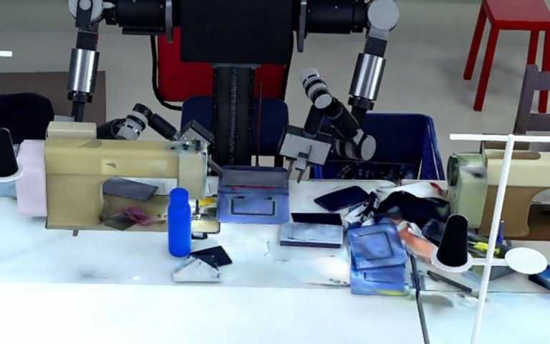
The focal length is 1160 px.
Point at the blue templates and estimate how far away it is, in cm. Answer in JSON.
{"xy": [362, 244], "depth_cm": 316.6}
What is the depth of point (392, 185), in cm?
343.7
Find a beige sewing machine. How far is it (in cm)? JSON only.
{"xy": [83, 170], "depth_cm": 313.4}
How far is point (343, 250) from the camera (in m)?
3.156
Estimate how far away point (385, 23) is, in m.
3.446
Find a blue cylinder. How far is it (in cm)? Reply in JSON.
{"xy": [180, 223], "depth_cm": 302.6}
